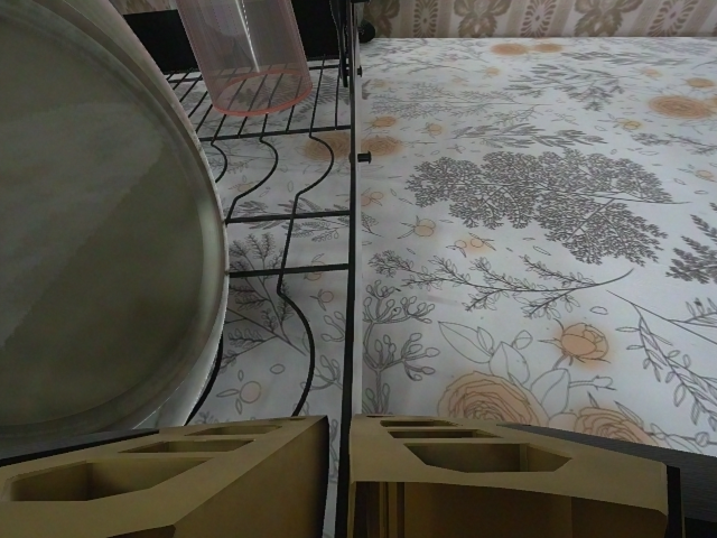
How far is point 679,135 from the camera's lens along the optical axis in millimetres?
210

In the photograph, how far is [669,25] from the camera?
0.342 meters

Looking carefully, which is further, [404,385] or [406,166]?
[406,166]

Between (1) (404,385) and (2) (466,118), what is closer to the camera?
(1) (404,385)

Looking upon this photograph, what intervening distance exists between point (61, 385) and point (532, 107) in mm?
326

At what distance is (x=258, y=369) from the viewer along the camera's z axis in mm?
130

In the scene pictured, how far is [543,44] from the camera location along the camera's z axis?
13.26 inches

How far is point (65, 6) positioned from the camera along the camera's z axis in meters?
0.045

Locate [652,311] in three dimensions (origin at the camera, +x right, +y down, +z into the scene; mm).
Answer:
(133, 19, 132)

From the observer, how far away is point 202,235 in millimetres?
79

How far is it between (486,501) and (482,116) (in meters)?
0.292

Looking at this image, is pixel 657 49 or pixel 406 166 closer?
pixel 406 166

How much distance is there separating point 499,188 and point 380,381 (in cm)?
14.7

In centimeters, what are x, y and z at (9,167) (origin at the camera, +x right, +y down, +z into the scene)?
(-4.7, -1.4, 3.9)

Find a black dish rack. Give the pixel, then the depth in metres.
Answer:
(322, 37), 0.288 metres

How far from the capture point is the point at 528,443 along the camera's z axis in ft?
0.082

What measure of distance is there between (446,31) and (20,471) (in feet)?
1.765

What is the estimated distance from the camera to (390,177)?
0.681 ft
